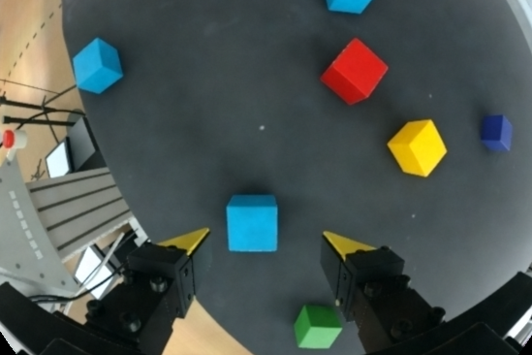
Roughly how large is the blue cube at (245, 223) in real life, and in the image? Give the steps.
Real size ≈ 3.0 cm
Endpoints: (227, 223), (276, 223)
Size in the image = 276 − 227 = 49 px
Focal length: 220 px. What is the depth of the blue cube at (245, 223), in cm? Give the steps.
Distance from the camera = focal length × real size / size in the image = 220 × 3.0 / 49 = 13.5 cm
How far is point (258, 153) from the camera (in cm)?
15.4
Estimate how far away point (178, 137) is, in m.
0.151
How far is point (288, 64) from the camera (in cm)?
14.9
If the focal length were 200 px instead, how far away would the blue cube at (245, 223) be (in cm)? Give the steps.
Distance from the camera = focal length × real size / size in the image = 200 × 3.0 / 49 = 12.2 cm
